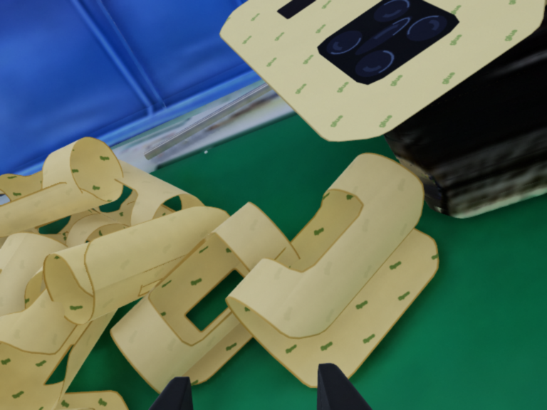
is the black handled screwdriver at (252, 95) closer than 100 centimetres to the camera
Yes
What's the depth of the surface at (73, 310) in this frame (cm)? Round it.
Around 30 centimetres
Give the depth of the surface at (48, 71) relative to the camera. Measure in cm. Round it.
Around 46 centimetres
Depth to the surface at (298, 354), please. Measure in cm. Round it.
Around 28 centimetres
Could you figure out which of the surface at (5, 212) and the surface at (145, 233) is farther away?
The surface at (5, 212)
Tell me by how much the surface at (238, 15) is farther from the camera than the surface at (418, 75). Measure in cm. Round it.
Around 9 centimetres
